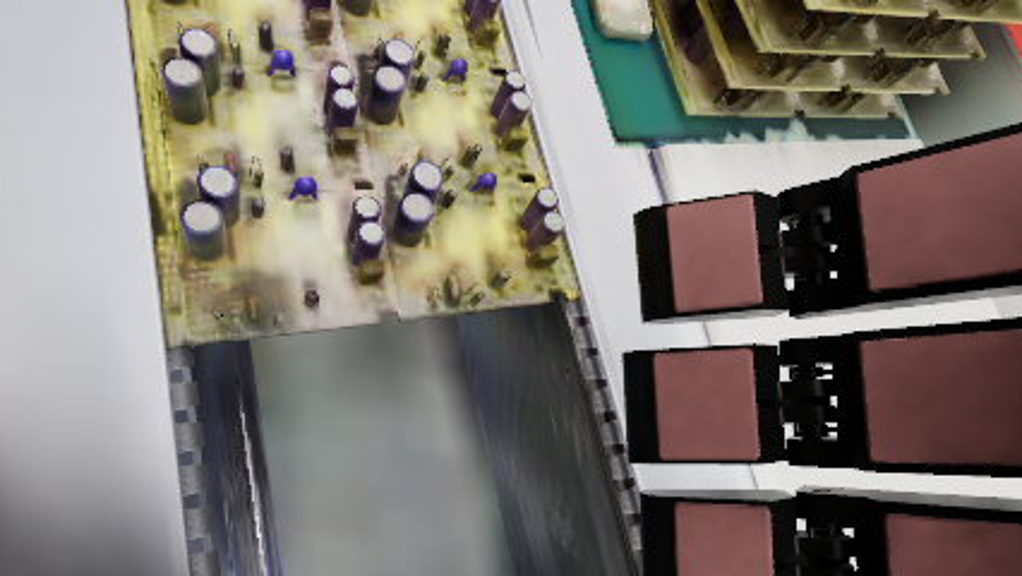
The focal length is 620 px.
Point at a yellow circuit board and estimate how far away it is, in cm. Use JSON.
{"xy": [433, 133], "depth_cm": 24.2}
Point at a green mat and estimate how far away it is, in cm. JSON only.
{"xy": [629, 97], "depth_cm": 28.0}
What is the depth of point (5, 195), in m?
0.185
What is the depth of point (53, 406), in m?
0.173
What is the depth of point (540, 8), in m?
0.279
